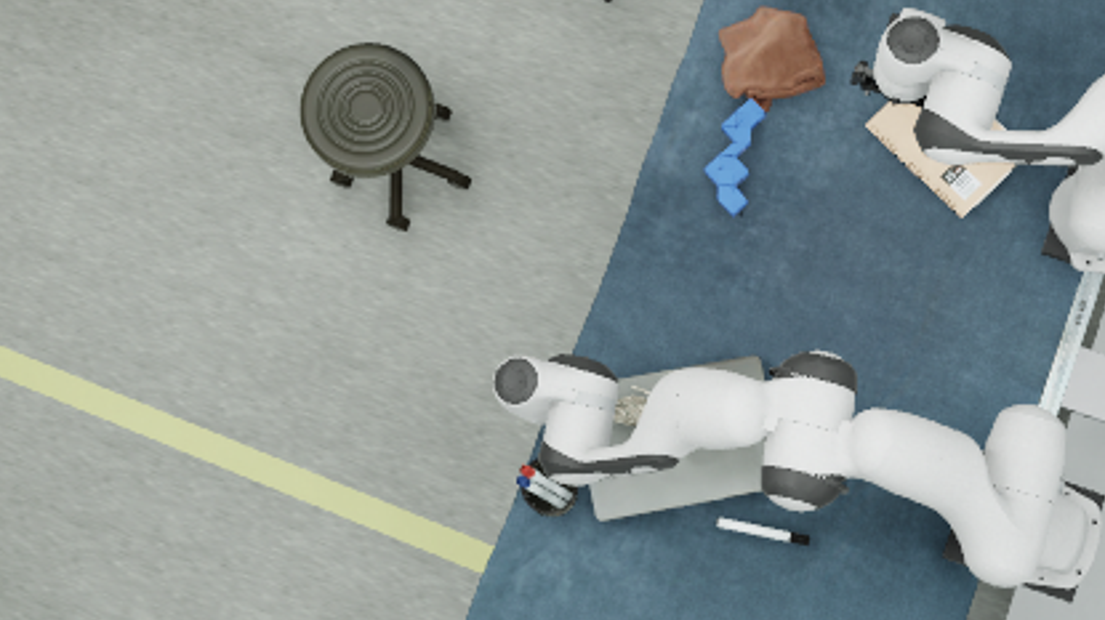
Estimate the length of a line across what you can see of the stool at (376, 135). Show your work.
Real span ≈ 21.6 cm
Opposite edges: (332, 167), (433, 97)
Span in the image = √((433 - 332)² + (167 - 97)²) = 123 px
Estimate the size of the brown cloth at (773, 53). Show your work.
Real span ≈ 16.2 cm
Opposite edges: (721, 79), (811, 36)
Span in the image = √((811 - 721)² + (79 - 36)²) = 100 px
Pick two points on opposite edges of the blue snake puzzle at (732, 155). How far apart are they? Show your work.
Real span ≈ 17.1 cm
Opposite edges: (722, 207), (744, 104)
Span in the image = √((744 - 722)² + (207 - 104)²) = 105 px
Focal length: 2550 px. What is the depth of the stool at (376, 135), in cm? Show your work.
Depth = focal length × real span / span in the image = 2550 × 21.6 / 123 = 447.8 cm
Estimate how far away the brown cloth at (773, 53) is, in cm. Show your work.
Depth = focal length × real span / span in the image = 2550 × 16.2 / 100 = 413.1 cm
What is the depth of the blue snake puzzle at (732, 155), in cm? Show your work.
Depth = focal length × real span / span in the image = 2550 × 17.1 / 105 = 415.3 cm
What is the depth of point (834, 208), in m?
4.064
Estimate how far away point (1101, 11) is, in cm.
409.3
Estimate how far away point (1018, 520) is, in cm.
350.5
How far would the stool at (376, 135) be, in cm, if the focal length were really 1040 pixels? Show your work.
Depth = focal length × real span / span in the image = 1040 × 21.6 / 123 = 182.6 cm
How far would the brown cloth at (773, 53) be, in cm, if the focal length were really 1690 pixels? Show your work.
Depth = focal length × real span / span in the image = 1690 × 16.2 / 100 = 273.8 cm
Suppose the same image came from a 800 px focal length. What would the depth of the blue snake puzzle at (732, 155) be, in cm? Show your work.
Depth = focal length × real span / span in the image = 800 × 17.1 / 105 = 130.3 cm
